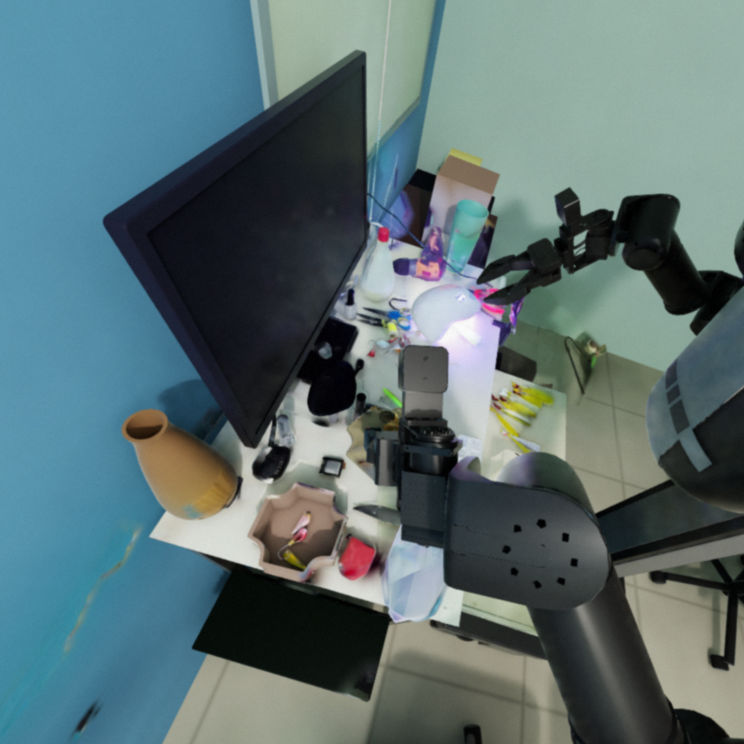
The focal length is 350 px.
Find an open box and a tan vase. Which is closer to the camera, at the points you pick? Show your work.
Open box: at (276, 535), depth: about 56.8 cm
Tan vase: at (180, 490), depth: about 46.6 cm
Depths: 46.6 < 56.8
Closer: tan vase
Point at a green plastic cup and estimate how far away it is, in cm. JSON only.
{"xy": [468, 229], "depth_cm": 93.5}
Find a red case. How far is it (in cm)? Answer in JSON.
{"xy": [354, 551], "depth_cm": 56.0}
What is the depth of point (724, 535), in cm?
62.1
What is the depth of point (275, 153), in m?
0.424
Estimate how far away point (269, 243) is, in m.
0.457
